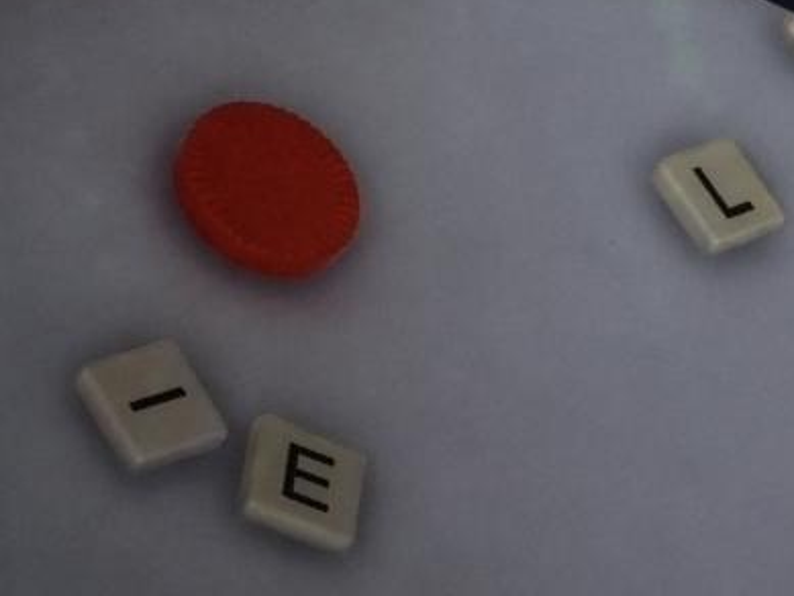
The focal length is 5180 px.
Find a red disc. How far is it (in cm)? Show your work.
Position in the image: (305, 221)
Endpoints: (189, 128), (342, 250)
Apparent size = √((342 - 189)² + (250 - 128)²) = 196 px
True size ≈ 3.2 cm
Depth = focal length × true size / apparent size = 5180 × 3.2 / 196 = 84.6 cm
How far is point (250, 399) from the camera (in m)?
0.837
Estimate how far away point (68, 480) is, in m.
0.808
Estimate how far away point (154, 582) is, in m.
0.804
